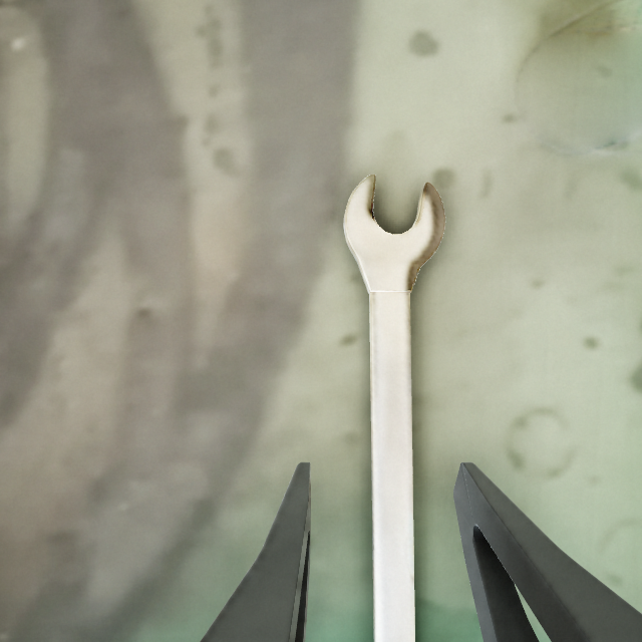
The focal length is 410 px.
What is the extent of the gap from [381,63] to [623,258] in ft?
0.342

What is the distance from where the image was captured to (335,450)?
0.138m

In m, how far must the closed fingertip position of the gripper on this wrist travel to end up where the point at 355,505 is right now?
0.031

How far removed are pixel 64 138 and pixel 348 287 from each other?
10.9cm

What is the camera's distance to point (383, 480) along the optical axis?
0.132 metres

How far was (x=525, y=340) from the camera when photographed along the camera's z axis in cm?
13.8

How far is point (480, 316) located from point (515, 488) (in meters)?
0.058

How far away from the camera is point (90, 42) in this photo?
142 millimetres

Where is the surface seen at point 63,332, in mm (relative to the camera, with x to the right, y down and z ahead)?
(-87, 4, 140)

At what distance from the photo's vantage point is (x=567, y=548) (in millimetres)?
137

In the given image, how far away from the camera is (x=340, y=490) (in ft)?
0.453

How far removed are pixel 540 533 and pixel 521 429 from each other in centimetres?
6.0

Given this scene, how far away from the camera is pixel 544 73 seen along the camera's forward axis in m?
0.140

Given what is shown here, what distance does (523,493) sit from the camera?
0.451 ft

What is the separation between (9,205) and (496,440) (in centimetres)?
18.2

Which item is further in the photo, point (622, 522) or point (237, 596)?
point (622, 522)

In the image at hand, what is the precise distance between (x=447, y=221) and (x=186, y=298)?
9.2 cm

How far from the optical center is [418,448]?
5.43 inches

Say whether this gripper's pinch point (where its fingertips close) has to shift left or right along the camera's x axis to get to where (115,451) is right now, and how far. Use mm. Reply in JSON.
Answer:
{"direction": "left", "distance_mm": 86}

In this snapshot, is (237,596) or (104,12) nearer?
(237,596)

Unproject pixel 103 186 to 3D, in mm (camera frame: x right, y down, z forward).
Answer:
(-74, -46, 141)

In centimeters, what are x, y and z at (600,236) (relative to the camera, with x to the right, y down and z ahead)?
(9.4, -2.8, 13.9)

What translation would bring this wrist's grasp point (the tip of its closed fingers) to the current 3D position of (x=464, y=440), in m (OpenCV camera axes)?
(0.031, -0.003, 0.024)

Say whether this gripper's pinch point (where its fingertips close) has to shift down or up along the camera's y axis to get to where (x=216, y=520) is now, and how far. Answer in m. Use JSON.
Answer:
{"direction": "down", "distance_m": 0.024}
